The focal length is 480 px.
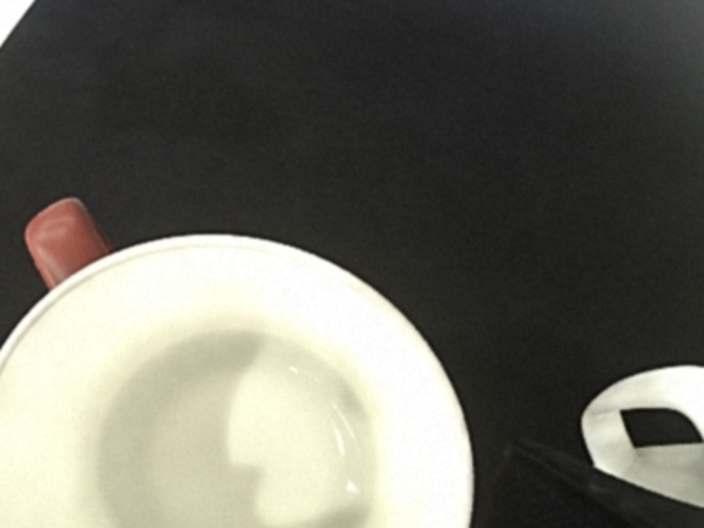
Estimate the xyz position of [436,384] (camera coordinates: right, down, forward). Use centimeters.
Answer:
(1.3, 1.9, 7.4)

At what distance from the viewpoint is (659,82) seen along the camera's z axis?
24.8 cm

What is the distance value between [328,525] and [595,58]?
0.886 ft

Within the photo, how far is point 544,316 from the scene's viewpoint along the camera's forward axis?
0.178 metres

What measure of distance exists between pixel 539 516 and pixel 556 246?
144 mm

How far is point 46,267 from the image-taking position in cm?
8.5

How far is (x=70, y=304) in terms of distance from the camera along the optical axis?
73 mm

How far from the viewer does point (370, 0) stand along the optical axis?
0.230m

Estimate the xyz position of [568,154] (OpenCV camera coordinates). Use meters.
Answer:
(0.104, -0.049, 0.211)

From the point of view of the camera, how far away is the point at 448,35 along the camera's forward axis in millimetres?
228

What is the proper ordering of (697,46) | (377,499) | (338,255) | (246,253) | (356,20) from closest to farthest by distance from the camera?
(246,253) < (377,499) < (338,255) < (356,20) < (697,46)

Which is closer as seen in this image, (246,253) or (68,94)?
(246,253)

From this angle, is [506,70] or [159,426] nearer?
[159,426]

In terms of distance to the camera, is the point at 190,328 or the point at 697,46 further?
the point at 697,46

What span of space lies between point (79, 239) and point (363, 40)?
17.7 cm

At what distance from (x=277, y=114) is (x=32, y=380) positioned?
14.9cm

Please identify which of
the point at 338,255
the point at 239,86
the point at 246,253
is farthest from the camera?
the point at 239,86

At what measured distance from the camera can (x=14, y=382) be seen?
0.224ft

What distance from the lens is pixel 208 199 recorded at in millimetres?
175

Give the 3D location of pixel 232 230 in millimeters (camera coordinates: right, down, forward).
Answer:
(-43, -12, 172)

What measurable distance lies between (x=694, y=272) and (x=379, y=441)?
178mm

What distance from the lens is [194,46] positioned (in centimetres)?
20.2

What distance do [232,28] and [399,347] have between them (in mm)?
191
